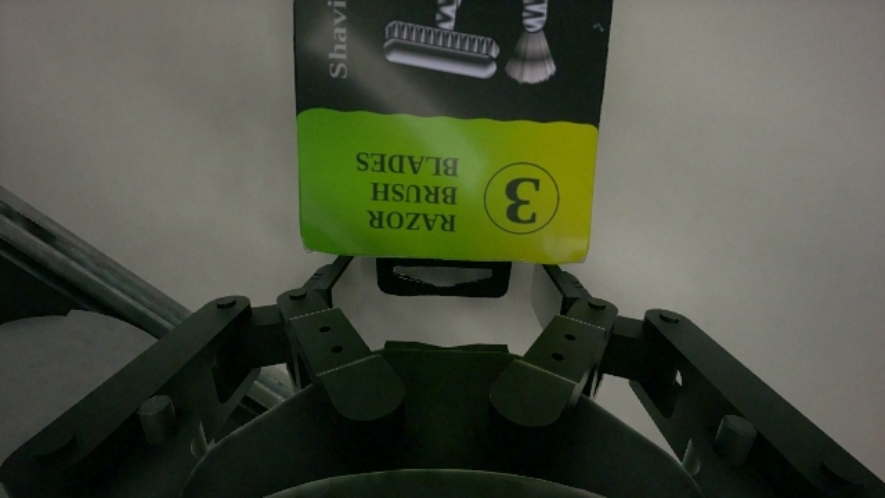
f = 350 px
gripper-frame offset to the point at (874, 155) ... 0.201 m right, 0.048 m up, 0.033 m forward
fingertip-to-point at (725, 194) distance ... 0.140 m
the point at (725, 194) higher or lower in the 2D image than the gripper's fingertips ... higher
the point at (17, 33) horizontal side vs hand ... left
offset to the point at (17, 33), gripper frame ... 0.196 m left, 0.101 m up, 0.039 m forward
